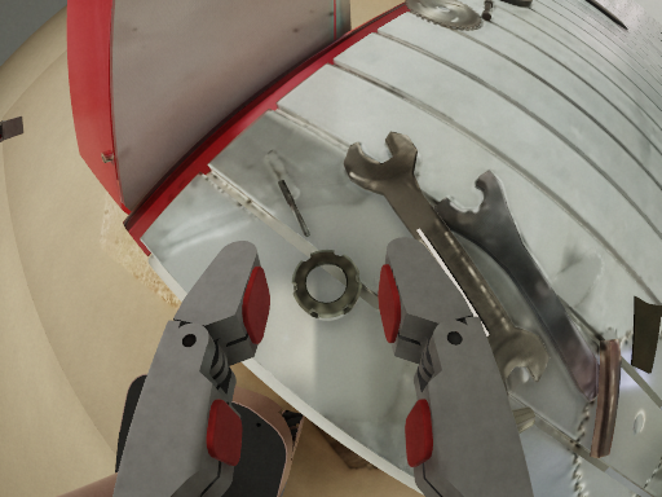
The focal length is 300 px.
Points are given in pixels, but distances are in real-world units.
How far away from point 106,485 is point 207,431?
0.54m

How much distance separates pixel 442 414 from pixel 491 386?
20 millimetres

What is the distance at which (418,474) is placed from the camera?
8.4cm

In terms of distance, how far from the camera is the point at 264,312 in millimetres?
141

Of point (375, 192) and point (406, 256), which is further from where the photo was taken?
point (375, 192)

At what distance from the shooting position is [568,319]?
0.18 m

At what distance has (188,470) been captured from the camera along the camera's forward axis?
65mm

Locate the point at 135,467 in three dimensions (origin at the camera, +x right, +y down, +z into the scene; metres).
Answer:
(-0.060, 0.067, 0.062)

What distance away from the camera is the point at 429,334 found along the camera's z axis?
4.38 inches

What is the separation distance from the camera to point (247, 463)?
60.0cm

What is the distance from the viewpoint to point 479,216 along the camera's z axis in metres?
0.21

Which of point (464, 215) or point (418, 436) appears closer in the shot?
point (418, 436)

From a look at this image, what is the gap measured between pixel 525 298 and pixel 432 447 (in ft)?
0.56

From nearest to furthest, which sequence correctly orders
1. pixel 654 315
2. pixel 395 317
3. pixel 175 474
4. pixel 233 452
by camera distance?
pixel 175 474 → pixel 233 452 → pixel 395 317 → pixel 654 315

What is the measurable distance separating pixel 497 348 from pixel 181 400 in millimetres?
190

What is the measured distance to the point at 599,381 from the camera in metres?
0.16

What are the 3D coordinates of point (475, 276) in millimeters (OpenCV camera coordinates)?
(100, 19, 194)
